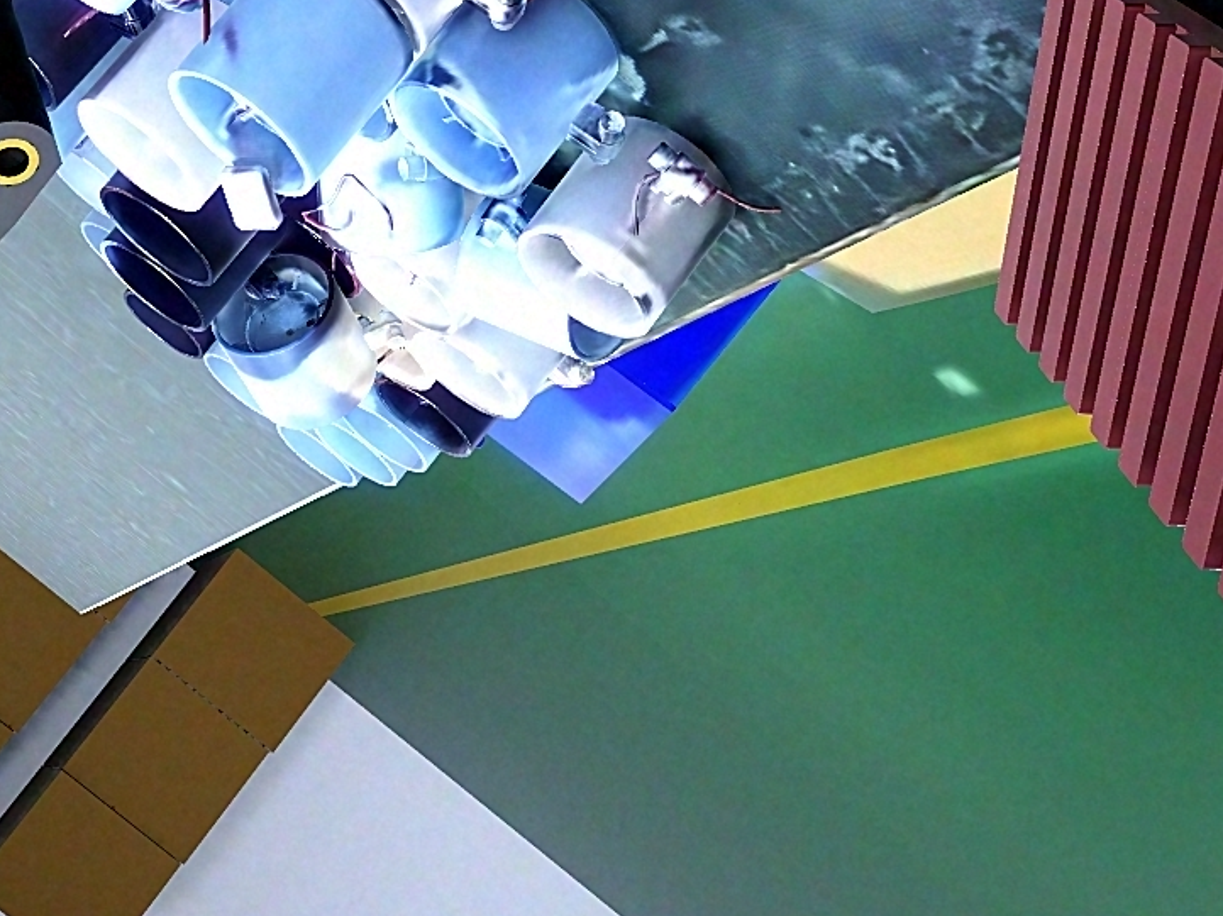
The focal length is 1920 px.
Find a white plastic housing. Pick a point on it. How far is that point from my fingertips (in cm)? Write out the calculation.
Where the fingertips would meet: at (292, 67), depth: about 12.3 cm
White plastic housing: at (605, 220), depth: about 64.7 cm
Ahead = object depth - fingertip depth = 64.7 - 12.3 = 52.4 cm
Right of the fingertips: about 8.5 cm
Down from the fingertips: about -4.4 cm
Total distance = sqrt(ahead^2 + right^2 + down^2) = sqrt(52.4^2 + 8.5^2 + (-4.4)^2) = 53.3 cm
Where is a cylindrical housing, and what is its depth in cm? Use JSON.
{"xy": [310, 331], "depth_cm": 79.2}
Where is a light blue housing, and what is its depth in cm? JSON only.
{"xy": [283, 53], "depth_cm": 57.9}
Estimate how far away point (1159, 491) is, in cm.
9.3
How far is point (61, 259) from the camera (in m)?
1.31
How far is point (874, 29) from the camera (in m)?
0.55
